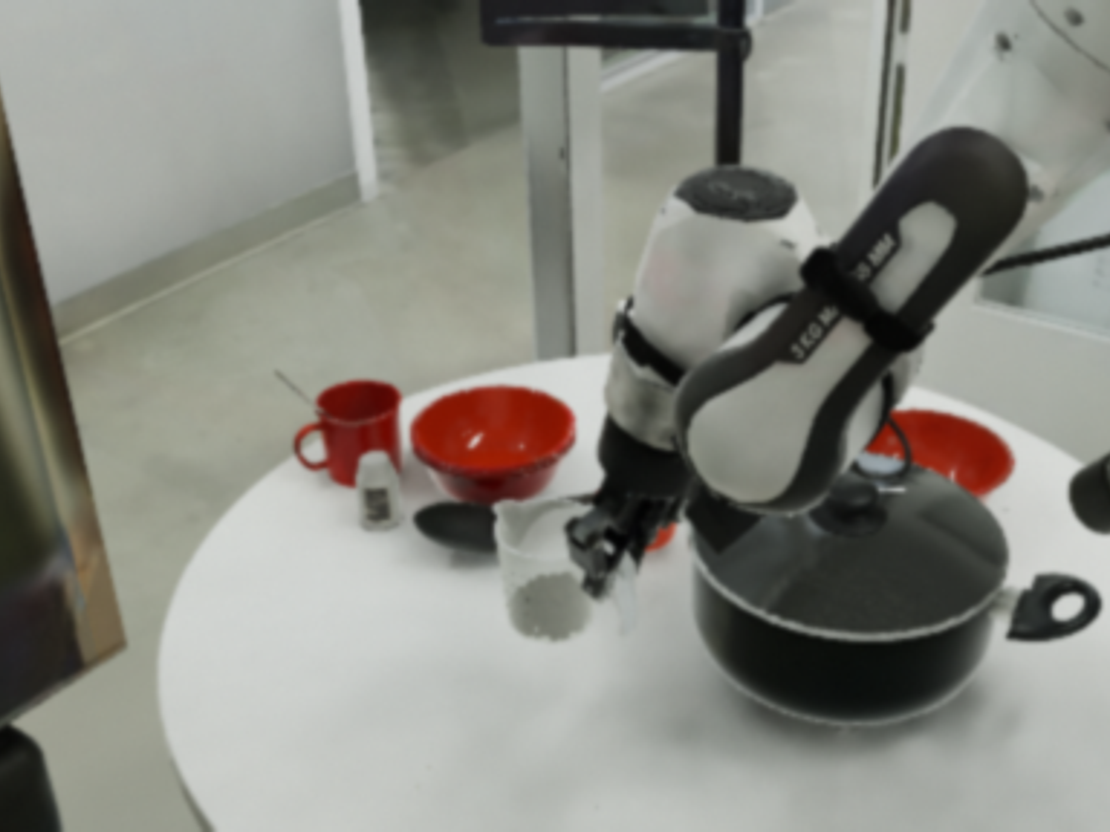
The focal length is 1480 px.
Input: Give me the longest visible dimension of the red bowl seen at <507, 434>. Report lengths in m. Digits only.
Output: 0.16
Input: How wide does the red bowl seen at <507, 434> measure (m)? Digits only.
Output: 0.09
